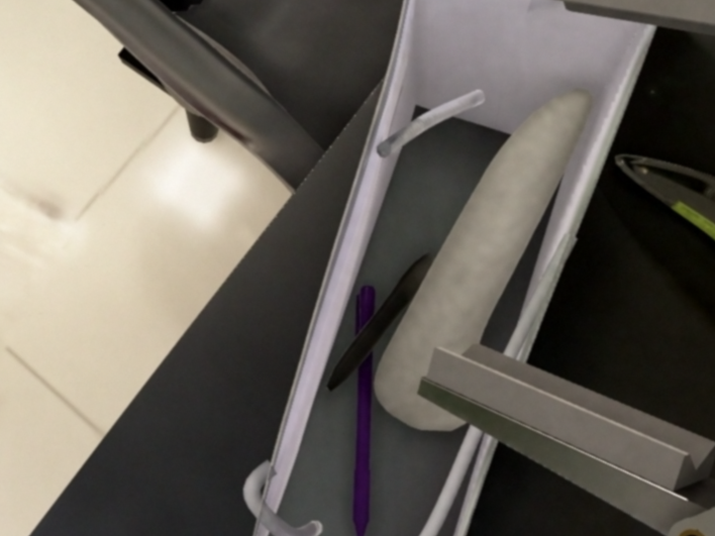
3D dist the black pen seen at (407, 283) to the purple pen seen at (366, 379) ... 58 mm
nearer the camera, the purple pen seen at (366, 379) or pixel (643, 438) ... pixel (643, 438)
depth to the black pen seen at (407, 283) ... 582 mm
